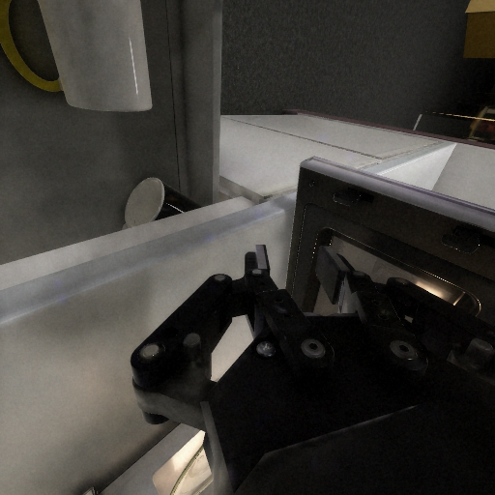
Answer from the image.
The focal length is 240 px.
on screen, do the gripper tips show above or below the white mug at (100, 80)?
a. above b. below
b. below
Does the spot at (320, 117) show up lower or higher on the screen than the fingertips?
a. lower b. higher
b. higher
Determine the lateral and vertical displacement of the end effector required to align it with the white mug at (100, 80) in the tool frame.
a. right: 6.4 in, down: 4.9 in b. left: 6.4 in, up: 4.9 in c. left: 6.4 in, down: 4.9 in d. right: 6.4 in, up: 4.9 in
b. left: 6.4 in, up: 4.9 in
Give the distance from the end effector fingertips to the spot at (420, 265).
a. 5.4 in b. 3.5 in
a. 5.4 in
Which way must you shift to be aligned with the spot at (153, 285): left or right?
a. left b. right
a. left
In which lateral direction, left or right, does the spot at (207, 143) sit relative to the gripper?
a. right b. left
b. left
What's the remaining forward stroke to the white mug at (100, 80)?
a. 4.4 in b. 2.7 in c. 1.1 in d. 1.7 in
a. 4.4 in
